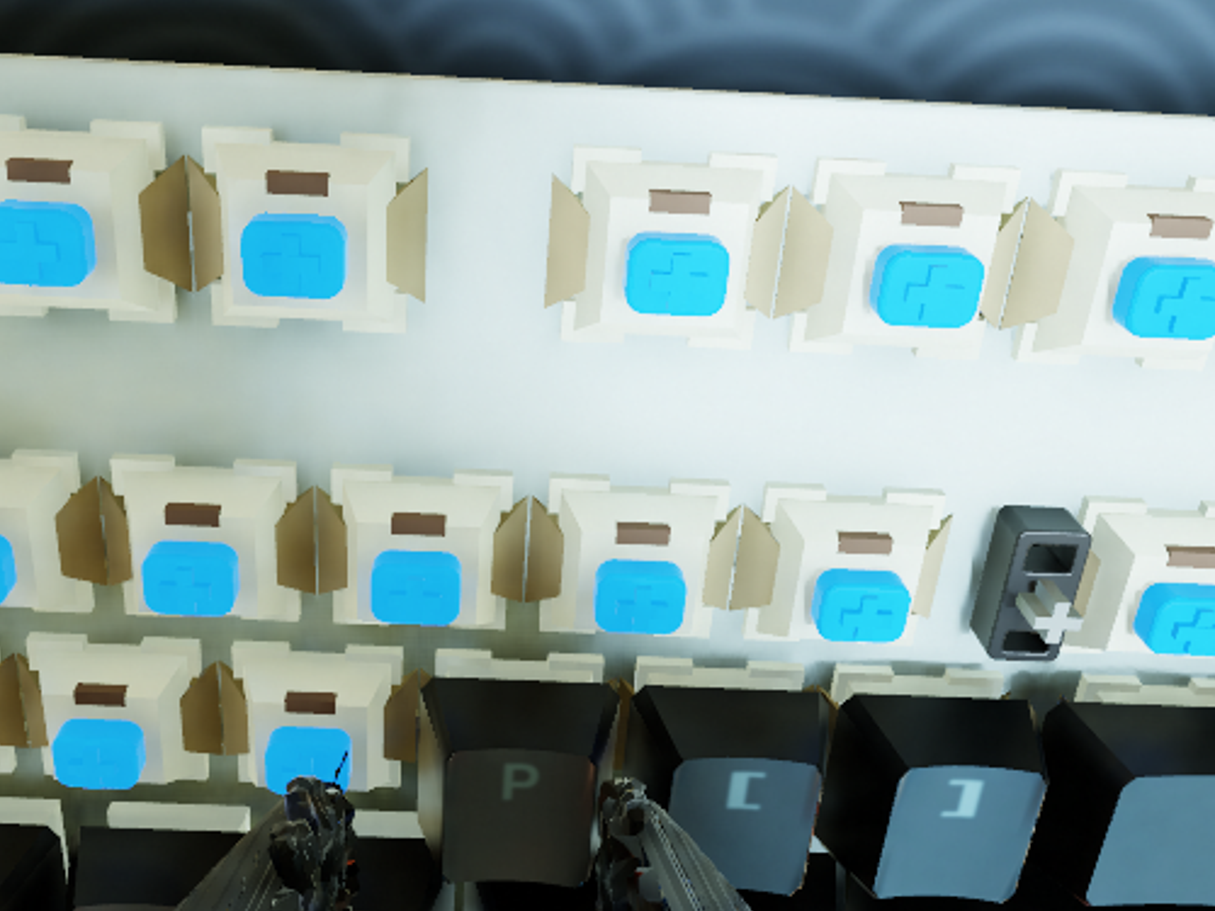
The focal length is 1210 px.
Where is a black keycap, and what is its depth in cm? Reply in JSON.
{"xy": [494, 798], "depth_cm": 10.2}
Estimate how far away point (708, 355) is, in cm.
10.1
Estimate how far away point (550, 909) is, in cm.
10.9
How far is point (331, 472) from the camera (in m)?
0.10
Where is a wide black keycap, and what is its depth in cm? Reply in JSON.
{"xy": [1109, 815], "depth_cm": 10.3}
